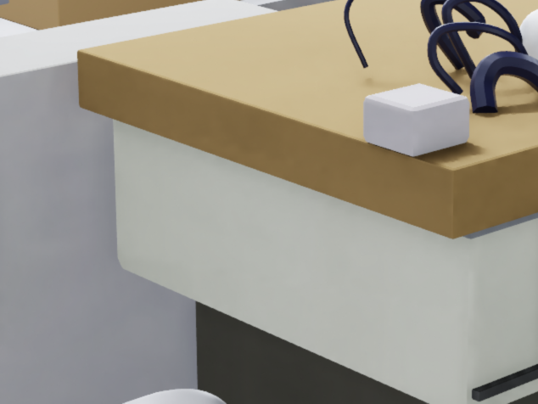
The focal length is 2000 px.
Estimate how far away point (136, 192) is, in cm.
123.7
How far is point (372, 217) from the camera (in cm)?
107.6
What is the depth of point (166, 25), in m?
1.345
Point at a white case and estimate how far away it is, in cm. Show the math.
Pixel: (410, 107)
Edge pixels: (363, 119), (469, 119)
Span in pixels = 469 - 363 = 106 px
Real span ≈ 5.5 cm
Depth = focal length * real span / span in pixels = 2000 * 5.5 / 106 = 103.8 cm
